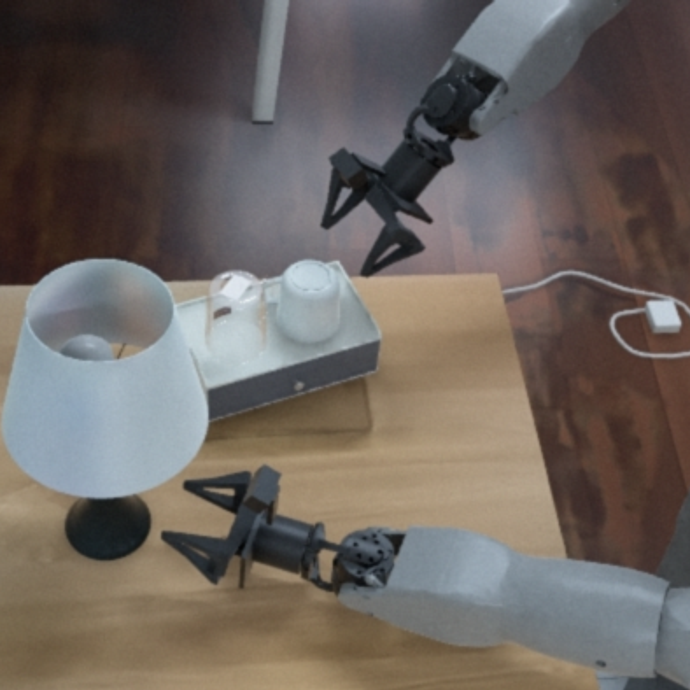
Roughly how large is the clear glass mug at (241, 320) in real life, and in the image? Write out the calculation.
True span ~ 11.4 cm
Opposite edges: (239, 364), (244, 271)
Apparent span = sqrt((244 - 239)**2 + (364 - 271)**2) = 93 px
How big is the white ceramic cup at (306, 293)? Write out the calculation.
True span ~ 10.1 cm
Opposite edges: (306, 261), (306, 342)
Apparent span = 342 - 261 = 81 px
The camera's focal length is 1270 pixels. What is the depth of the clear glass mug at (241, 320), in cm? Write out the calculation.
Depth = focal length * true span / apparent span = 1270 * 11.4 / 93 = 155.7 cm
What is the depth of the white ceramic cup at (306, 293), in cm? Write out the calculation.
Depth = focal length * true span / apparent span = 1270 * 10.1 / 81 = 158.4 cm
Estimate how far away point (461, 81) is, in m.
1.427
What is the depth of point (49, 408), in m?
1.208
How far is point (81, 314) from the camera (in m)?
1.340
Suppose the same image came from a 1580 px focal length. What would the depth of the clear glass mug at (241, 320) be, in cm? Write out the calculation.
Depth = focal length * true span / apparent span = 1580 * 11.4 / 93 = 193.7 cm
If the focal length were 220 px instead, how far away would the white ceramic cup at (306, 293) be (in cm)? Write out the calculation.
Depth = focal length * true span / apparent span = 220 * 10.1 / 81 = 27.4 cm
